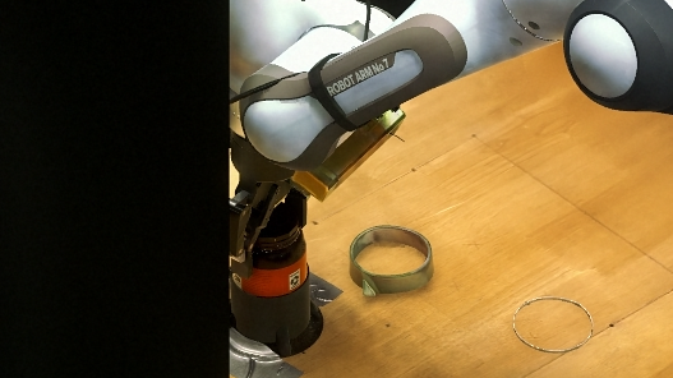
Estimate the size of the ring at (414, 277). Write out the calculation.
Physical span ≈ 8.5 cm
Opposite edges: (348, 264), (432, 254)
Span in pixels = √((432 - 348)² + (264 - 254)²) = 85 px
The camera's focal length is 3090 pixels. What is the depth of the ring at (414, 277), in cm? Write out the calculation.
Depth = focal length × physical span / span in pixels = 3090 × 8.5 / 85 = 309.0 cm
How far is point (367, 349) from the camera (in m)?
3.040
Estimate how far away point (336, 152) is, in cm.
284.8
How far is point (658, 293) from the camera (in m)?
3.096
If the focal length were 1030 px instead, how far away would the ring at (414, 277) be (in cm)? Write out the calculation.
Depth = focal length × physical span / span in pixels = 1030 × 8.5 / 85 = 103.0 cm
